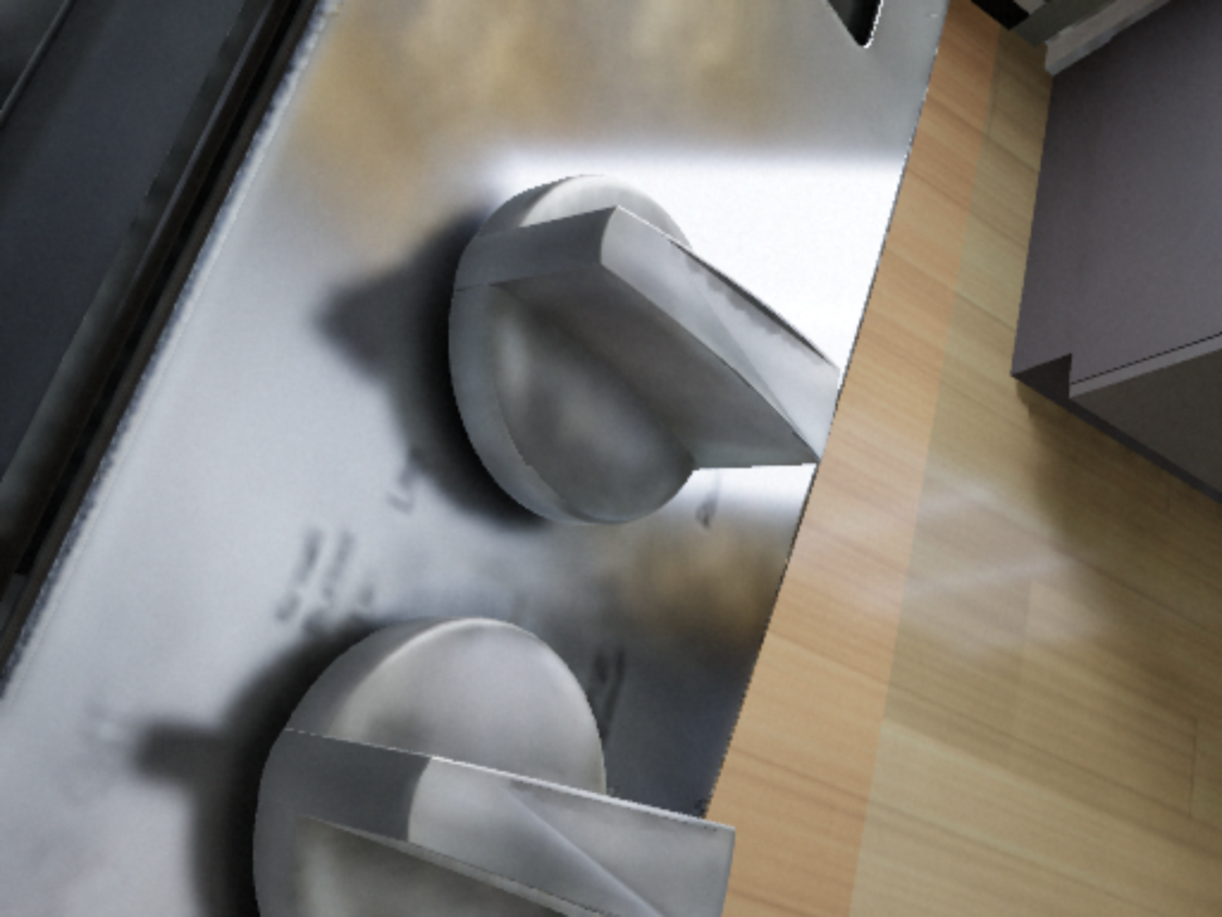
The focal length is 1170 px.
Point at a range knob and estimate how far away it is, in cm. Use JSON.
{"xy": [698, 376], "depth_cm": 15.8}
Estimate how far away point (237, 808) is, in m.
0.13
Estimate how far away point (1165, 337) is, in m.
1.40
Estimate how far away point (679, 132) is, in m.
0.20
